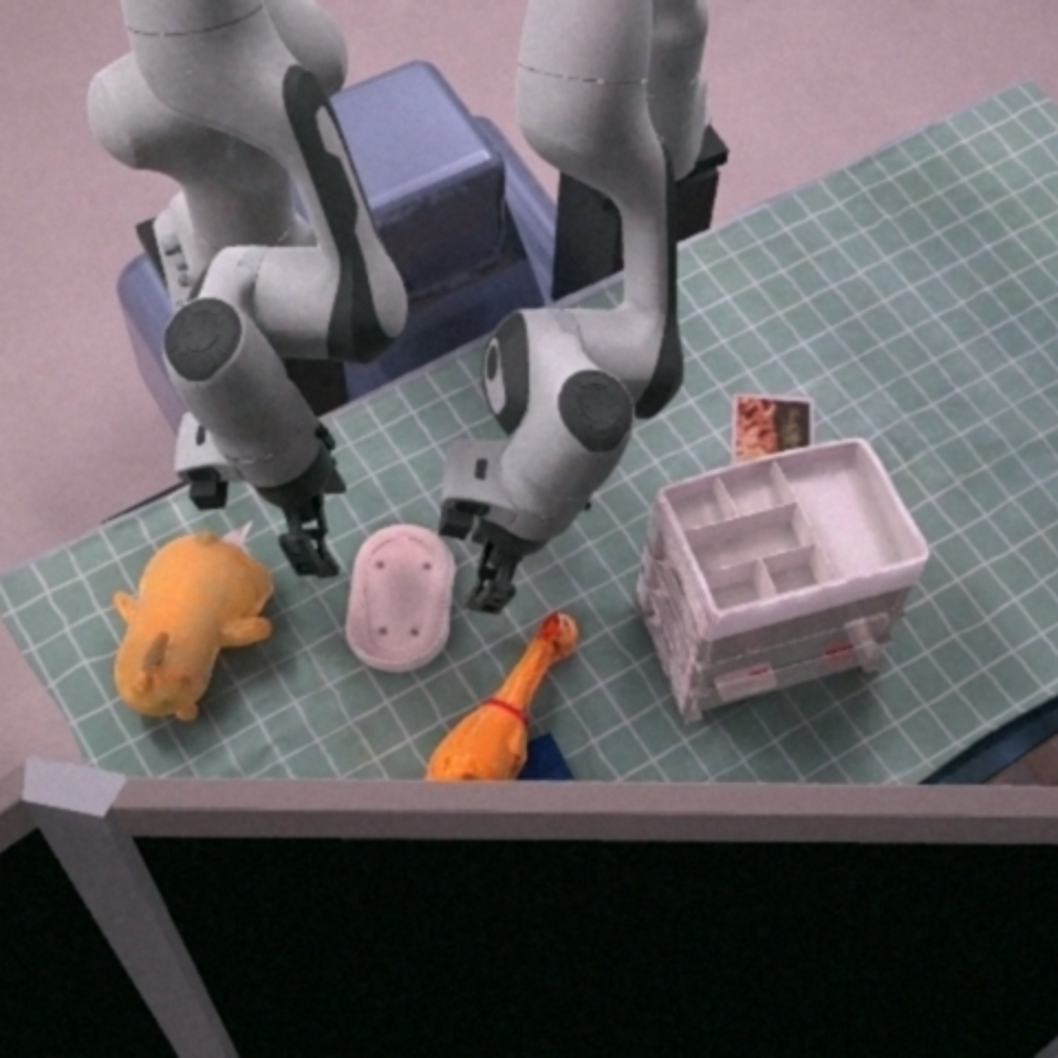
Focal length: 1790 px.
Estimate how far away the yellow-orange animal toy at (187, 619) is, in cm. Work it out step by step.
Physical size ≈ 18.2 cm
Opposite edges: (121, 694), (246, 553)
Apparent size = √((246 - 121)² + (694 - 553)²) = 188 px
Depth = focal length · physical size / apparent size = 1790 · 18.2 / 188 = 173.3 cm
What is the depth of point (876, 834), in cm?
70.4
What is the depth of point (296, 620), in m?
1.83
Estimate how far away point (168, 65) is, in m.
1.39
